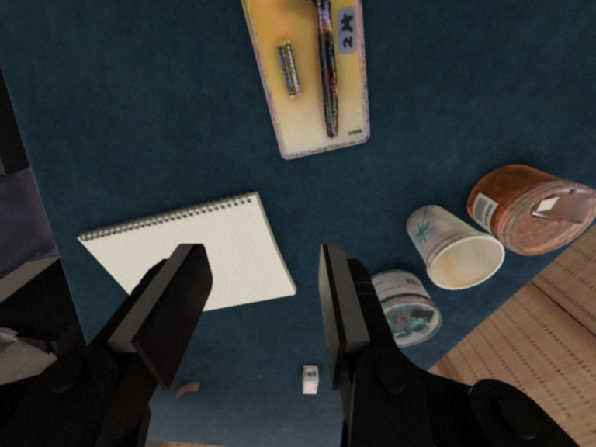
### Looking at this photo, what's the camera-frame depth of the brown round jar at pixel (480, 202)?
273 millimeters

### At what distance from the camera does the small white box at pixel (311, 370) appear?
491 millimeters

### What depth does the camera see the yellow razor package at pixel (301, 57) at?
214 millimeters

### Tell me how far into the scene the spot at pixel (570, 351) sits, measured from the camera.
649 millimeters

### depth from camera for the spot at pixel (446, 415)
42 millimeters

